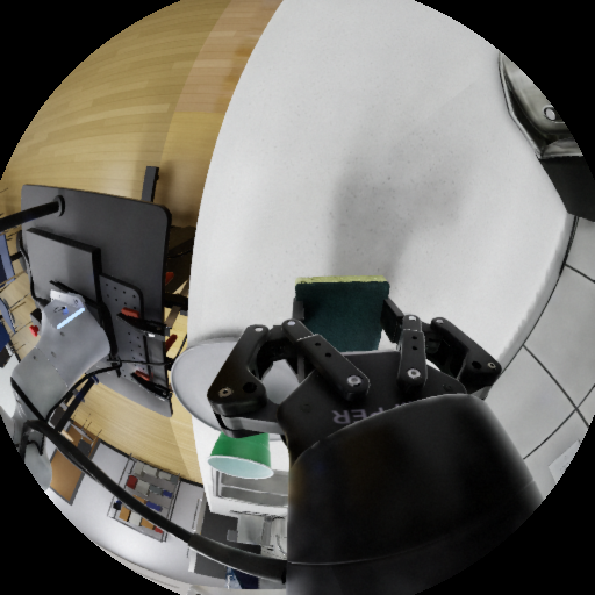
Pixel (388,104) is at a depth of 15 cm.
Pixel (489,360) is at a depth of 8 cm.
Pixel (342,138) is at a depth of 17 cm.
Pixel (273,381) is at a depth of 30 cm.
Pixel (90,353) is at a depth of 29 cm.
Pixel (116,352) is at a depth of 39 cm.
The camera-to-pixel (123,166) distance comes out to 82 cm.
